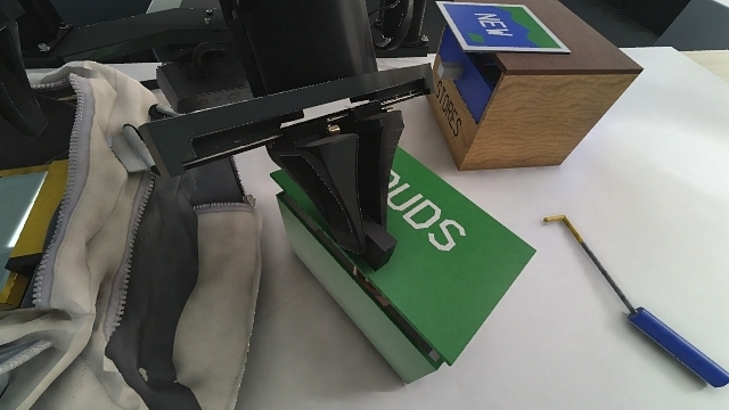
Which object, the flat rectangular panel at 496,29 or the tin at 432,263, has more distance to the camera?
the flat rectangular panel
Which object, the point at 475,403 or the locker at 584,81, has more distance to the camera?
the locker at 584,81
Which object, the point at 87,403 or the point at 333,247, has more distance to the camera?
the point at 333,247
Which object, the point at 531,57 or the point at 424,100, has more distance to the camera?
the point at 424,100
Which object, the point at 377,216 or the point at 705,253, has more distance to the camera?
the point at 705,253
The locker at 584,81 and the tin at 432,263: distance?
My estimate is 26.6 cm.
